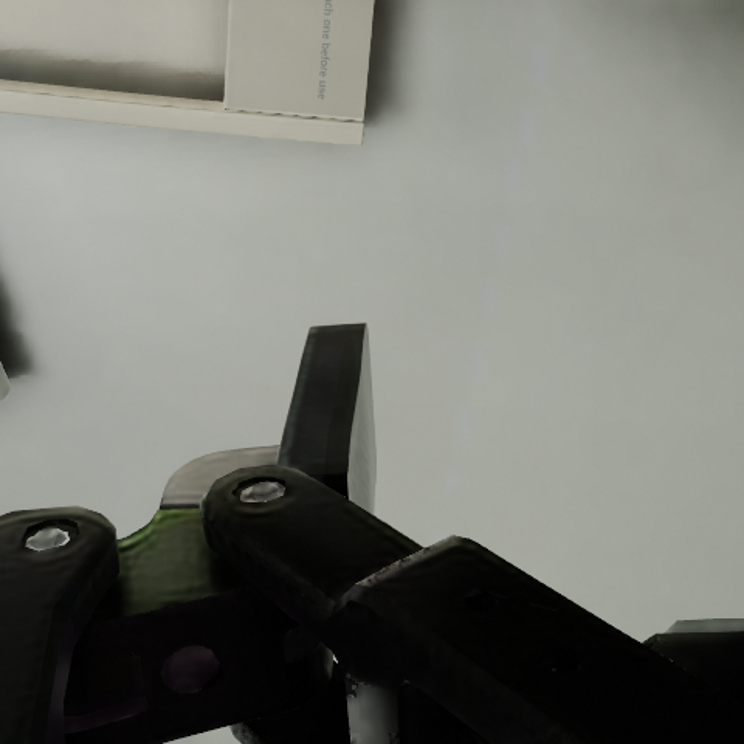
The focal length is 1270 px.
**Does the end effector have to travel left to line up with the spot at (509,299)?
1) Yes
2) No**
1

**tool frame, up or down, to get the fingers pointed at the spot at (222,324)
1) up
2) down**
2

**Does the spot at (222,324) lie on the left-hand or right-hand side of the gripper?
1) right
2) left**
2

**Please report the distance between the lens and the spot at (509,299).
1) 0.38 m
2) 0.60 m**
1

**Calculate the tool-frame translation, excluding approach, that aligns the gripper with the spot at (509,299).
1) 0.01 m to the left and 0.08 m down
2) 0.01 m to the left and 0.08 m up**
1

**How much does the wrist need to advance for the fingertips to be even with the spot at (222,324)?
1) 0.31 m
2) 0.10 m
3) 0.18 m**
3

